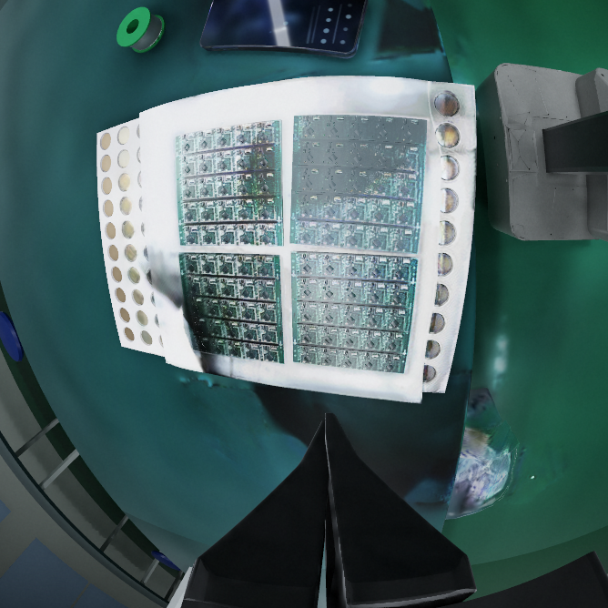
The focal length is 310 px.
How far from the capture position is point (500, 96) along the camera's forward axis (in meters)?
0.557

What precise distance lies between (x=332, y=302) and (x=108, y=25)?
483 millimetres

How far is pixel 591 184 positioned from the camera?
0.543m

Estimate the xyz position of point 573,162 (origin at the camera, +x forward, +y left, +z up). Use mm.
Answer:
(458, -614, 311)

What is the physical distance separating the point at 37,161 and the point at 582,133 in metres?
1.053

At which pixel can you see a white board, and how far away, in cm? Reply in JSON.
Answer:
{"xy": [450, 108], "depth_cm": 20.3}

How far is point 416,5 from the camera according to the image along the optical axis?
0.177 metres

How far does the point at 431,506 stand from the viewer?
0.392 metres

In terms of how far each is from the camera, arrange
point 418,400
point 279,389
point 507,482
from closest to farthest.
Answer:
point 418,400
point 279,389
point 507,482

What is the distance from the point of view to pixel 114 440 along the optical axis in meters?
0.542

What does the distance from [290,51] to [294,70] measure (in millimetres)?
20

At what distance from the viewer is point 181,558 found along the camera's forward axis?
80.4 cm

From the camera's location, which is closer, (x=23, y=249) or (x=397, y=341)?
(x=397, y=341)

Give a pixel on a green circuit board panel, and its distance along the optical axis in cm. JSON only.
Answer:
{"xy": [232, 211], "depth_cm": 27.5}

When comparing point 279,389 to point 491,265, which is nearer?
point 279,389

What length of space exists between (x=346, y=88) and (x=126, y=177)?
258 mm

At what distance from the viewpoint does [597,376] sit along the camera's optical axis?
964 millimetres

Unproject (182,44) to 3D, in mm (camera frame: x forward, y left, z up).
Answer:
(238, 139, 285)

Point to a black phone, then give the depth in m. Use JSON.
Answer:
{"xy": [272, 15], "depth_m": 0.202}

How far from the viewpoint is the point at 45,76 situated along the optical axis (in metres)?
0.285

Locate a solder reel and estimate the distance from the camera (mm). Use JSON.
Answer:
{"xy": [141, 26], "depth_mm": 209}
